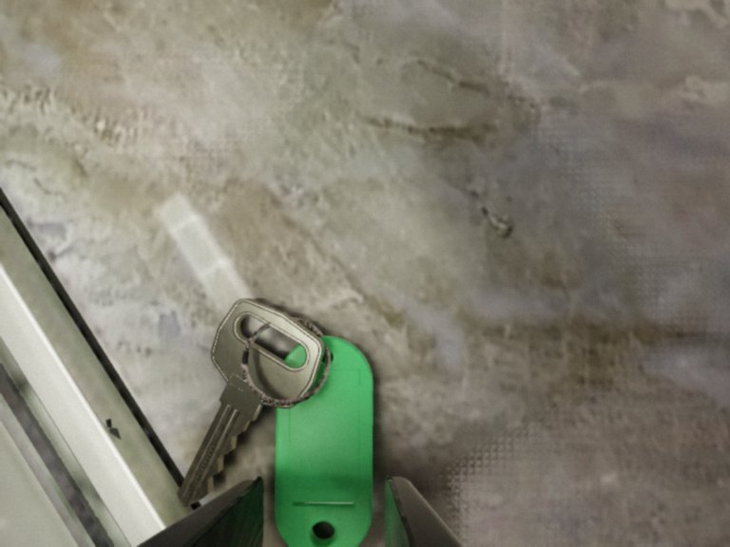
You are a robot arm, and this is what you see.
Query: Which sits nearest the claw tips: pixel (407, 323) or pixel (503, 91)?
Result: Pixel (407, 323)
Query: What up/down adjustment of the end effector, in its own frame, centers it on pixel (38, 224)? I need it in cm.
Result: Up by 6.1 cm
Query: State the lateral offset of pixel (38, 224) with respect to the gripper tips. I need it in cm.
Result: Left by 7.1 cm
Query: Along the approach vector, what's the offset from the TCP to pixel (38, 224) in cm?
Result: Roughly 1.8 cm
